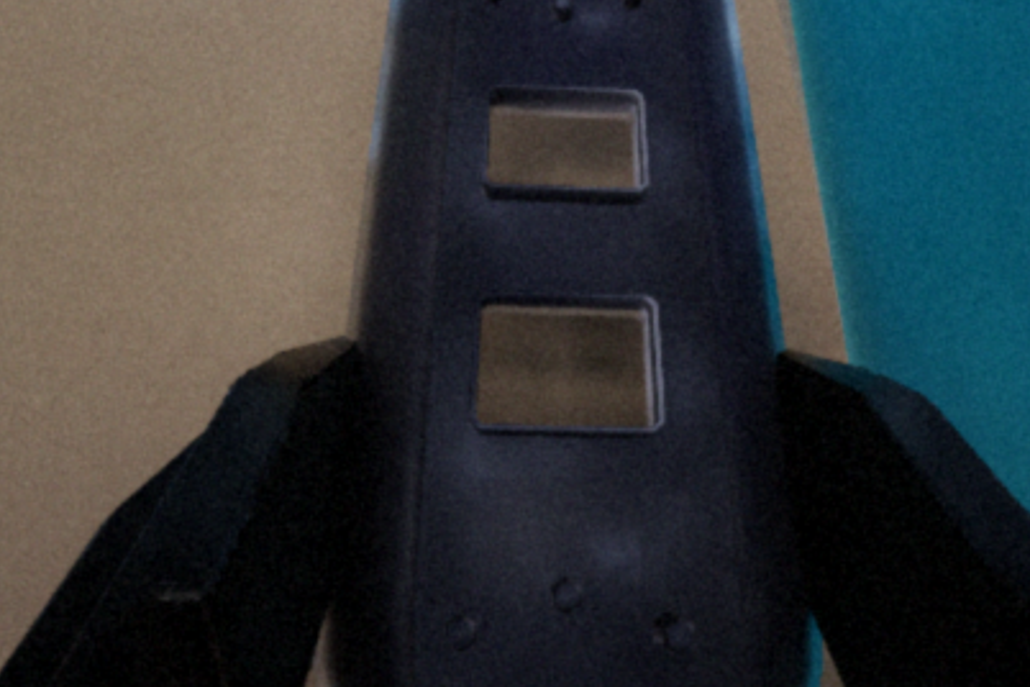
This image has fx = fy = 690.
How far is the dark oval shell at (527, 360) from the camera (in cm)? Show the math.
Actual size ~ 5.4 cm
Opposite edges: (359, 344), (775, 386)
Size in the image = sqrt((775 - 359)**2 + (386 - 344)**2) = 418 px
Distance = focal length * actual size / size in the image = 690 * 5.4 / 418 = 8.9 cm
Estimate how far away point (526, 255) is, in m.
0.108
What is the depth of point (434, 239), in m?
0.091
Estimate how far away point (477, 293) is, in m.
0.105
